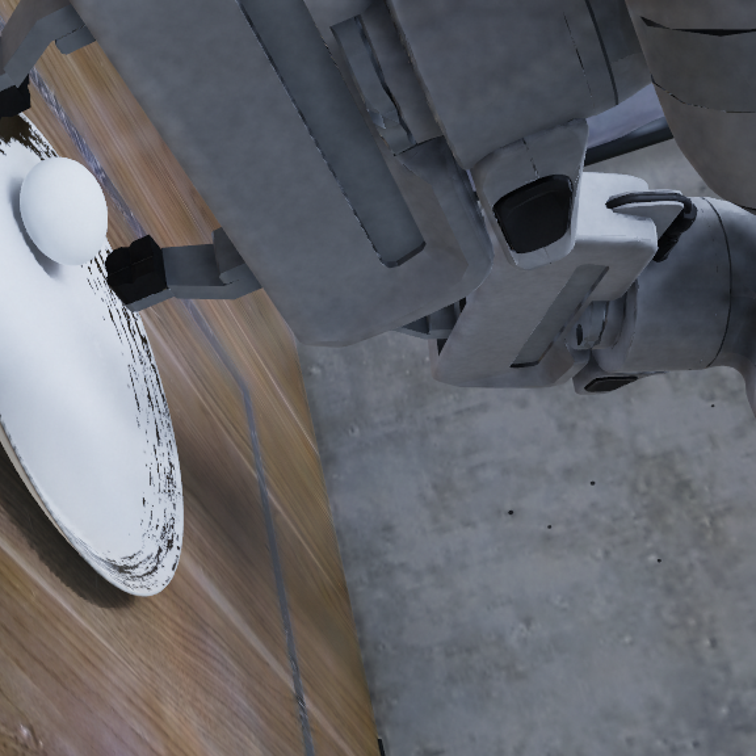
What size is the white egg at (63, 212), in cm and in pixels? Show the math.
Physical size ≈ 5.5 cm
Edges: (63, 157), (63, 264)
Size in the image = 264 - 157 = 107 px
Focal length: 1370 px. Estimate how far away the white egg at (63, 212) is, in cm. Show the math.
Depth = focal length · physical size / size in the image = 1370 · 5.5 / 107 = 70.4 cm
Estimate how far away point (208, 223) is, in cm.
117.8
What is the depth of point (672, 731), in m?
1.04
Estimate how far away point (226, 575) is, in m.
0.85
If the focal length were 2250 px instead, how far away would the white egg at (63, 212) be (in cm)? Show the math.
Depth = focal length · physical size / size in the image = 2250 · 5.5 / 107 = 115.7 cm
